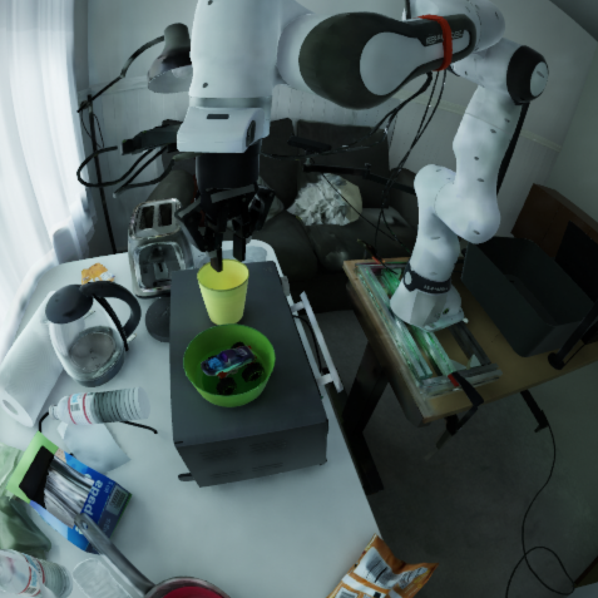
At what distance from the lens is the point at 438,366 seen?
78.7cm

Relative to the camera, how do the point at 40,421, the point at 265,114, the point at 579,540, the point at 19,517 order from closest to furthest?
the point at 265,114 < the point at 19,517 < the point at 40,421 < the point at 579,540

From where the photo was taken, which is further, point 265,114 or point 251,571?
point 251,571

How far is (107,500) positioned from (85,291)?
1.241ft

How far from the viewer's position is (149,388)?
646 millimetres

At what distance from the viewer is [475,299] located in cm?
105.5

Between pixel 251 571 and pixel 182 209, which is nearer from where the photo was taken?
pixel 182 209

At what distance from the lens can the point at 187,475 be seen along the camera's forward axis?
1.501 ft

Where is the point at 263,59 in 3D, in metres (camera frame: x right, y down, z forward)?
(-0.036, -0.231, 0.269)

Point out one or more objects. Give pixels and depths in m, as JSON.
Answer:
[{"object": "zip bag box", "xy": [55, 500], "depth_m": 0.388}, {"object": "bottle", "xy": [95, 414], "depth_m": 0.529}, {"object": "orange snack bag", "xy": [399, 579], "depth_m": 0.353}, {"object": "glass kettle", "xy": [82, 354], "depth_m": 0.562}]

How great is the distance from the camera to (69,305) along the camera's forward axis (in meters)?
0.536

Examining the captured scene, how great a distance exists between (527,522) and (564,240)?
1.273 meters

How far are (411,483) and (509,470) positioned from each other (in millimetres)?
551

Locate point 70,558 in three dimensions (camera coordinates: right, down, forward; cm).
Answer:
(-40.0, 42.1, 35.7)

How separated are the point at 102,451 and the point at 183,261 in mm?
479

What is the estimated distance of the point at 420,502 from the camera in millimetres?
1158

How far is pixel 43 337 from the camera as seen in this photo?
0.581 meters

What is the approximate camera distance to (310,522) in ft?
1.566
